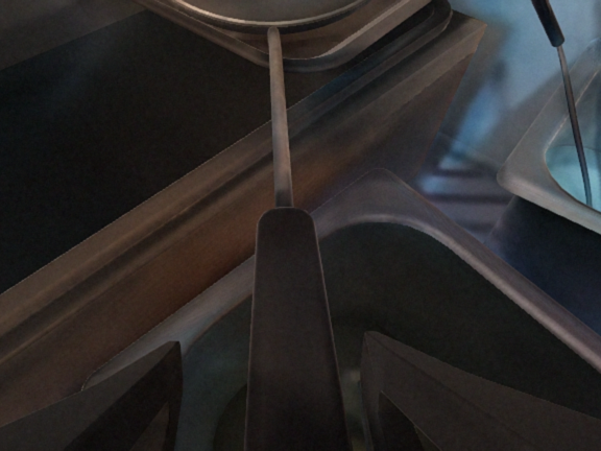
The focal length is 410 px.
What's the approach distance from the fingertips to the black handled ladle @ (546, 17)? (Unit: meters) Roughly is fine.

The axial distance from the jaws to the black handled ladle @ (546, 17) is 0.13 metres.

What planar move lines the claw up with the black handled ladle @ (546, 17), no forward motion? (Unit: meters) Roughly is fine.

To line the gripper up with the black handled ladle @ (546, 17), it should move 0.13 metres right and 0.09 metres up.

How far is the spot at pixel (45, 239) displaced sideways from the gripper fingers? (Unit: meters) Roughly is fine.

For the fingers to line up with the spot at pixel (45, 239), the hand should shift 0.13 metres left.

